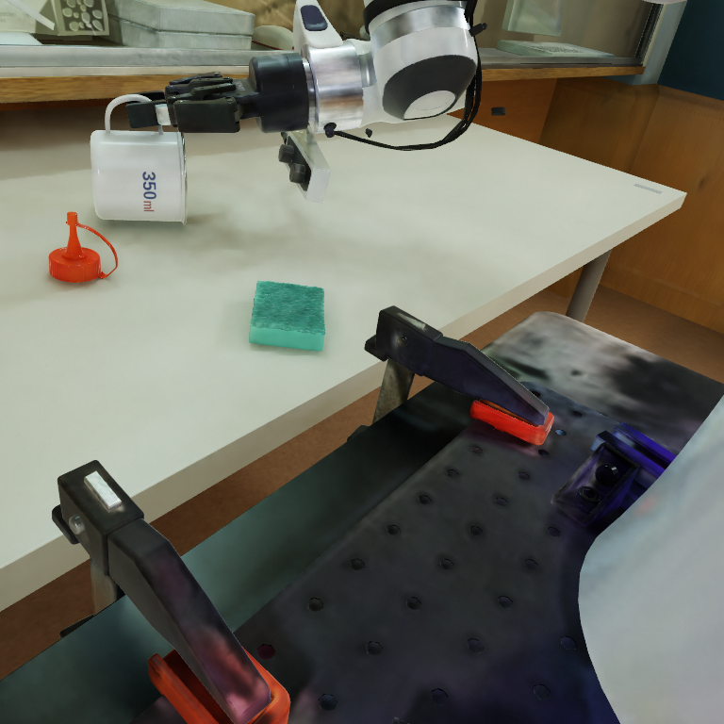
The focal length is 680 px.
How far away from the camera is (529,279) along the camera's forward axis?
0.780 metres

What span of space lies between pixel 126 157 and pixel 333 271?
0.746 ft

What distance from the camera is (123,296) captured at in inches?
22.75

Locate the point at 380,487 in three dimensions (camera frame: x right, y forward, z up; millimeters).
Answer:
(9, 315, -58)

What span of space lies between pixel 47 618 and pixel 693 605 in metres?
1.240

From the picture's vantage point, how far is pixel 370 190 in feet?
3.147

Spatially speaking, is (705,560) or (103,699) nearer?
(705,560)

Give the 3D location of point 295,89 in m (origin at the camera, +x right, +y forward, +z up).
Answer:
(-0.065, 0.669, 0.268)

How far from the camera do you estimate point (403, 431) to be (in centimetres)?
35.7

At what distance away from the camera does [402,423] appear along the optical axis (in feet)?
1.188

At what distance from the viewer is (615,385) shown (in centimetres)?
44.5

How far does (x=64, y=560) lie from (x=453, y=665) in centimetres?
23.4

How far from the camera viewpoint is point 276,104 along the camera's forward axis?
67.1 centimetres

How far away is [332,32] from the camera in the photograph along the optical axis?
2.249ft

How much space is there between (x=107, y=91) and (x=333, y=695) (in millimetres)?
801

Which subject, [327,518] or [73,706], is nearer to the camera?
[73,706]

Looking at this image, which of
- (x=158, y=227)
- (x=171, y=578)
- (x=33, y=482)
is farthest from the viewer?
(x=158, y=227)
